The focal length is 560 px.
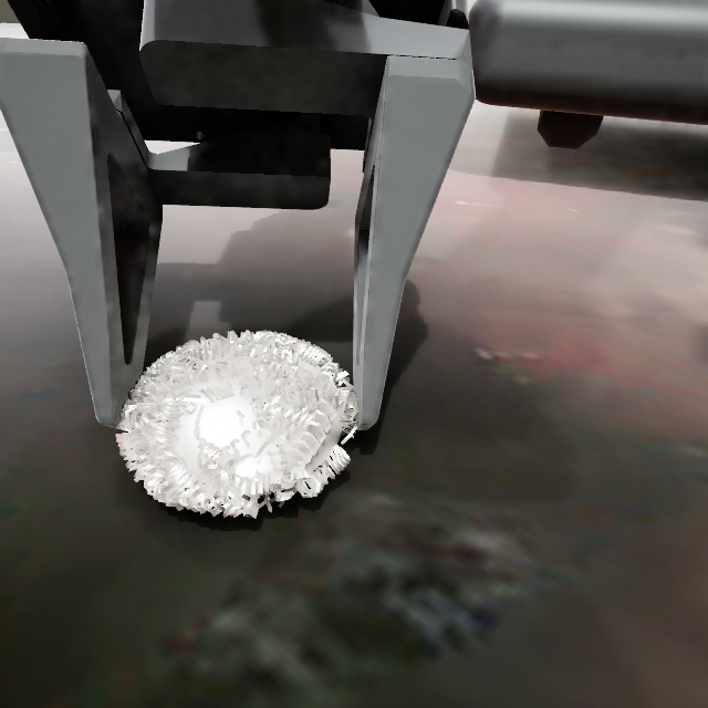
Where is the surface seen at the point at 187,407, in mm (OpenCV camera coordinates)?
(-36, 12, 124)

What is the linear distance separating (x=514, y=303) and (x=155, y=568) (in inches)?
6.54

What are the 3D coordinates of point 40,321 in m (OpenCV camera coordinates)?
(-0.105, -0.011, 0.190)

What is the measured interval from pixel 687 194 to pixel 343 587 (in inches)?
16.36

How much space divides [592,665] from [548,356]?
0.109 metres

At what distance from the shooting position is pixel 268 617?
10.1 cm

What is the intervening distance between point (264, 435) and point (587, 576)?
7.1 centimetres

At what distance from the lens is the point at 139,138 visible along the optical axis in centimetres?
15.0

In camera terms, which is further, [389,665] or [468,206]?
[468,206]

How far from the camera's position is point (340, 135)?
180mm

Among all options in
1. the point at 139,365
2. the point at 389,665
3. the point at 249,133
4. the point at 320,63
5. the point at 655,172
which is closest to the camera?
the point at 389,665

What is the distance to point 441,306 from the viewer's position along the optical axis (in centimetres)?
21.8

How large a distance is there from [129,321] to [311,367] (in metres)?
0.047

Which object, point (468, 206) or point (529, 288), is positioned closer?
point (529, 288)

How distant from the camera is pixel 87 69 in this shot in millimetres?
113

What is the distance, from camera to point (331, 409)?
5.12 inches

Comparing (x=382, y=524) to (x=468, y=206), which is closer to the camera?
(x=382, y=524)

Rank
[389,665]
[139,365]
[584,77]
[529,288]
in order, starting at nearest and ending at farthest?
[389,665]
[139,365]
[529,288]
[584,77]

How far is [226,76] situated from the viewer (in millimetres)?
124

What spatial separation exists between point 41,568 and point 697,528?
5.41 inches

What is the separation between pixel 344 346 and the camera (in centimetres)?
18.7

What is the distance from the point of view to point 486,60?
1.140 feet

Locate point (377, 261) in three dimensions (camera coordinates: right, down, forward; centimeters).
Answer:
(0.5, -2.0, 12.2)
